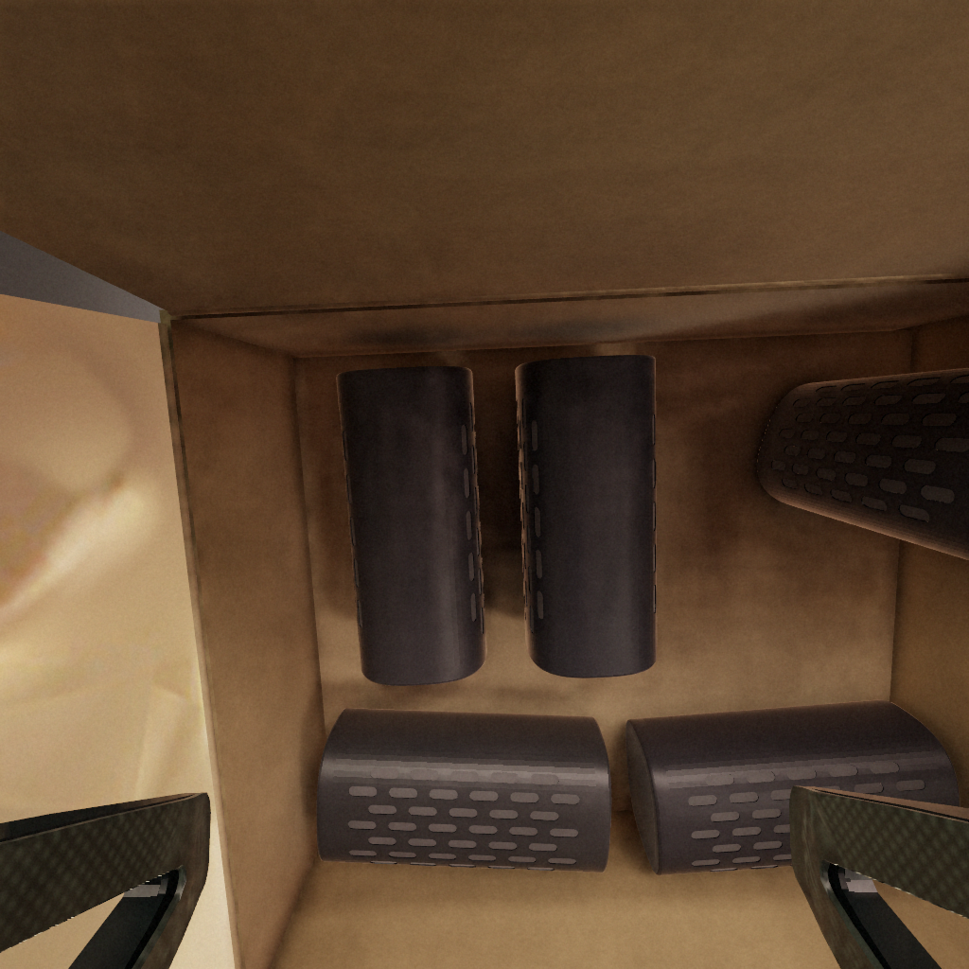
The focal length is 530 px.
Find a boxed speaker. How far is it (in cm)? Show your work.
Pixel: (431, 499)
Edges: (403, 367), (420, 685)
Size in the image = sqrt((420 - 403)**2 + (685 - 367)**2) = 318 px
Physical size ~ 20.1 cm
Distance from the camera = focal length * physical size / size in the image = 530 * 20.1 / 318 = 33.5 cm
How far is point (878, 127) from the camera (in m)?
0.135
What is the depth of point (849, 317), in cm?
34.7
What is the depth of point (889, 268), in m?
0.237
